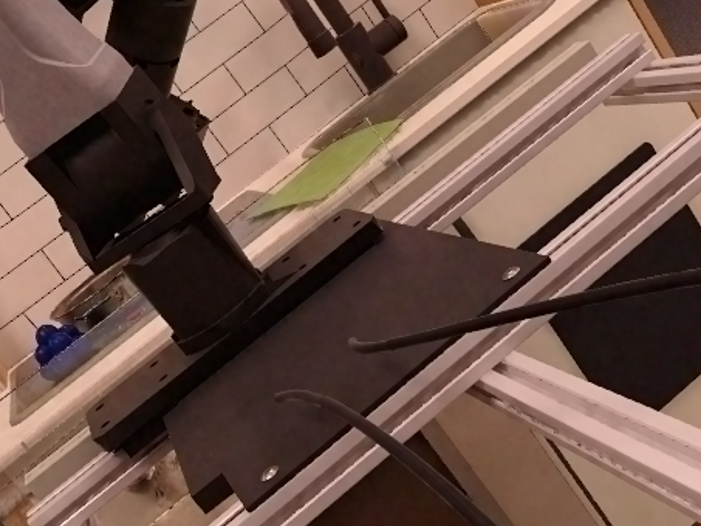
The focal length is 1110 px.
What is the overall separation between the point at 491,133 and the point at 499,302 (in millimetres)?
291

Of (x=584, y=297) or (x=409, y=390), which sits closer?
(x=584, y=297)

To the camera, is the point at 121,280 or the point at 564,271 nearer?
the point at 564,271

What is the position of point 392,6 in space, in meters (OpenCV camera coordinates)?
(0.042, -0.259, 1.124)

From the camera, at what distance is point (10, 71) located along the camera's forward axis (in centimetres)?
58.2

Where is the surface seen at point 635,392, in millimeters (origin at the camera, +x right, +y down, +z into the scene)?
(244, 111, 941)

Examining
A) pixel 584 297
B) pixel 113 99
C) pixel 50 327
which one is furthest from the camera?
pixel 50 327

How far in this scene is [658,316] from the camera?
3.083 feet

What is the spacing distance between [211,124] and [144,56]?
276 millimetres

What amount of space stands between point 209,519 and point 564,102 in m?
0.413

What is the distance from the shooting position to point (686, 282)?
0.269 m

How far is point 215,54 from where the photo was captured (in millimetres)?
1077

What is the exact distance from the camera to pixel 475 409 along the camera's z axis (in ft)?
2.944

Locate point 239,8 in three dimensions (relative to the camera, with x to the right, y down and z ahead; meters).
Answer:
(-0.108, -0.246, 1.079)

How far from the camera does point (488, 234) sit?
0.888 meters

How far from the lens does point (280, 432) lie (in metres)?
0.479

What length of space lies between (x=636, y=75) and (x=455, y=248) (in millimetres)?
217

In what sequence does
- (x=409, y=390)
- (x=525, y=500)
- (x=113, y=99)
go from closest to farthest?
1. (x=409, y=390)
2. (x=113, y=99)
3. (x=525, y=500)

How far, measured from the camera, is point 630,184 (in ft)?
1.586

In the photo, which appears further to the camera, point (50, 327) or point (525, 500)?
point (525, 500)

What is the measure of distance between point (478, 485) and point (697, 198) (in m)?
0.306

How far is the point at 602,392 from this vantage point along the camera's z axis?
39.0cm

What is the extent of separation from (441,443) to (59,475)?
1.085 feet
